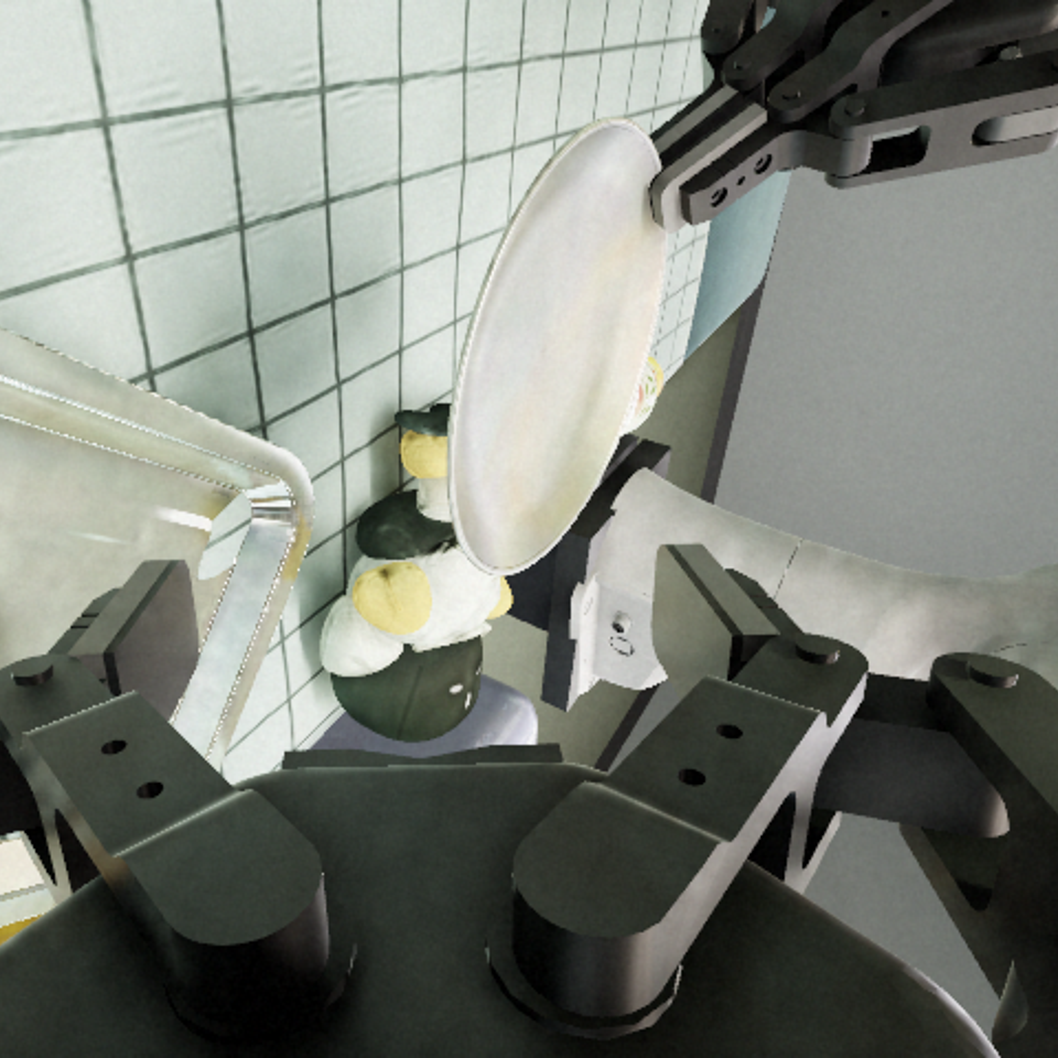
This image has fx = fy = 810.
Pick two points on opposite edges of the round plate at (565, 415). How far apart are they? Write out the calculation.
Real size ≈ 13.0 cm
Opposite edges: (482, 570), (632, 119)
Apparent size = √((632 − 482)² + (570 − 119)²) = 475 px
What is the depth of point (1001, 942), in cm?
8.4
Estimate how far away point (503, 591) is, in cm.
46.5
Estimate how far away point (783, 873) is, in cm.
8.7
